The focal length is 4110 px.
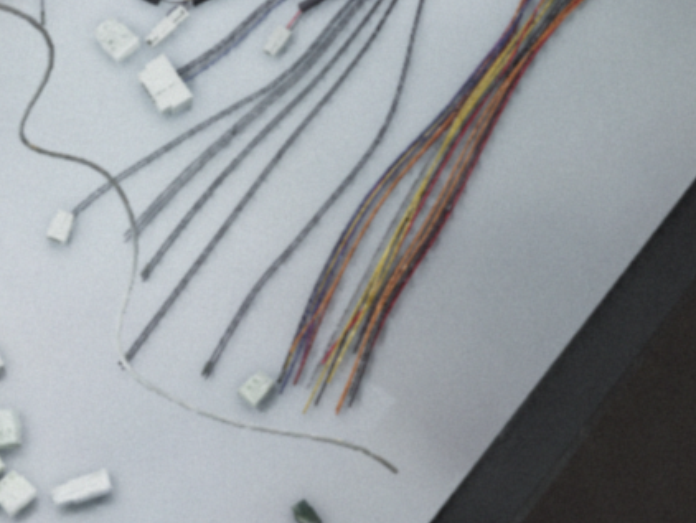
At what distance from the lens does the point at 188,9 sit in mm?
2575

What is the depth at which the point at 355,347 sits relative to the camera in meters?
2.496

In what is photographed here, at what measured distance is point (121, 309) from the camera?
2382 millimetres

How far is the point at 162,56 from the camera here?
255.4cm

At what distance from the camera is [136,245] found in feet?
7.846

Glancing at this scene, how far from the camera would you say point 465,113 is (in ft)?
8.372

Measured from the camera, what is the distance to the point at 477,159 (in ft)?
8.339

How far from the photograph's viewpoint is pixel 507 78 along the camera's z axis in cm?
256.2
